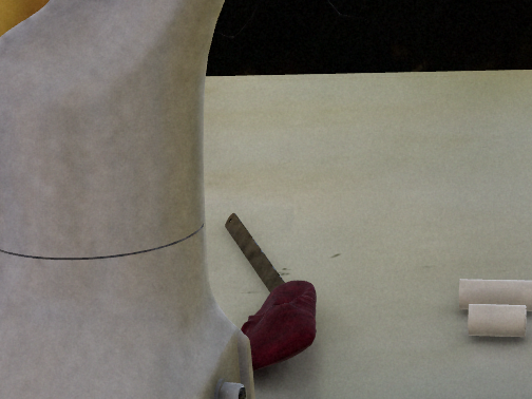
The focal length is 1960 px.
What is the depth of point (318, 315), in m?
1.241
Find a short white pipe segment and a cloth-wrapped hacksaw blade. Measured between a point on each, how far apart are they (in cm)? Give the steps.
Short white pipe segment: at (492, 318), depth: about 118.2 cm
Cloth-wrapped hacksaw blade: at (283, 331), depth: about 113.0 cm
Difference across the image: about 12.7 cm
Depth difference = 118.2 - 113.0 = 5.2 cm
Total distance = sqrt(difference across the image^2 + depth difference^2) = sqrt(12.7^2 + 5.2^2) = 13.7 cm
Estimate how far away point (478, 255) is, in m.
1.344
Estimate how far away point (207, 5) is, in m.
0.896
